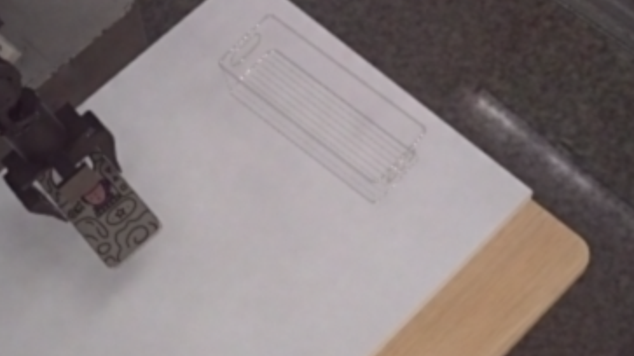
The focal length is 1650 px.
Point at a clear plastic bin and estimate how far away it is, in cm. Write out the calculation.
Position in the image: (282, 82)
Edge pixels: (238, 42), (406, 171)
Apparent span = sqrt((406 - 238)**2 + (171 - 42)**2) = 212 px
True span ~ 26.3 cm
Distance = focal length * true span / apparent span = 1650 * 26.3 / 212 = 204.7 cm
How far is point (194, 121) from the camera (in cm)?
206.3
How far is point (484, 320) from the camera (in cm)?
193.3
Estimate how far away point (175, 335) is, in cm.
191.2
